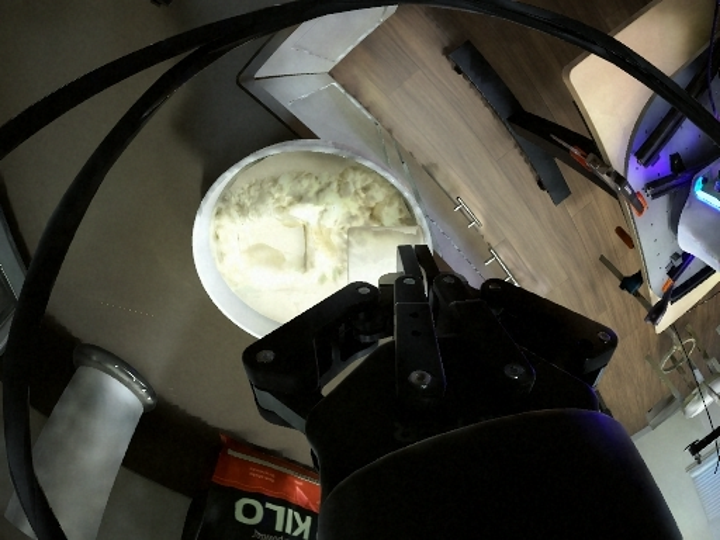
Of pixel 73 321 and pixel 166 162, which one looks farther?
pixel 73 321

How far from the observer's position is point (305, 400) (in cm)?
8.8

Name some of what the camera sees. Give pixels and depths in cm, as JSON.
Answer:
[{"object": "white bowl", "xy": [210, 277], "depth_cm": 22.9}]

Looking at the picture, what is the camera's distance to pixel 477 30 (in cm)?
87.1

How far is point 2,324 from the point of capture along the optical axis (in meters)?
0.229

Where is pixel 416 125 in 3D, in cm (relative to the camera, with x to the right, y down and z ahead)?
(20.0, -50.7, 108.2)

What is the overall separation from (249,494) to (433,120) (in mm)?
1178

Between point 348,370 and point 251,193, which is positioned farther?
point 348,370

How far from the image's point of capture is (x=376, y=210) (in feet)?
0.709

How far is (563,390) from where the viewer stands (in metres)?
0.076

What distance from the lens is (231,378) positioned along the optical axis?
402 mm

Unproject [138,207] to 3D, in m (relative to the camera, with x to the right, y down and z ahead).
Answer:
(-0.210, -0.059, 0.262)

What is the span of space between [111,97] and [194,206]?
0.425 feet

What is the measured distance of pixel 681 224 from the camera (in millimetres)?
353

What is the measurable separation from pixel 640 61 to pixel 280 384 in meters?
0.150

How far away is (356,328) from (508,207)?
1.305m

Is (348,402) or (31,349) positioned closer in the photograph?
(31,349)

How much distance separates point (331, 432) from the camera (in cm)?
7.1
